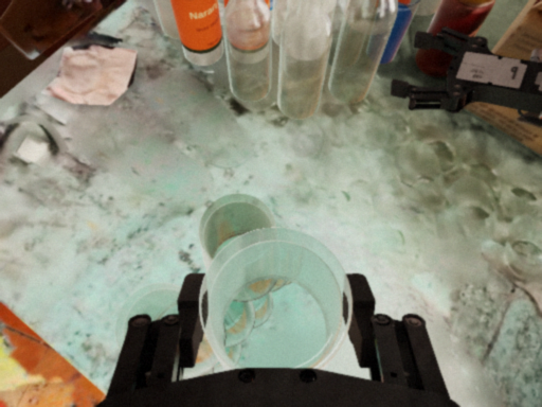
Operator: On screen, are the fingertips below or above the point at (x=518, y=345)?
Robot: Above.
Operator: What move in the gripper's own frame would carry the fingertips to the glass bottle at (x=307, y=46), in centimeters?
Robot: 4.6 centimetres to the right; 7.7 centimetres up; 43.9 centimetres forward.
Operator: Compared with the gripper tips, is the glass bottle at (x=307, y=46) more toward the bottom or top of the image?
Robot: Top.
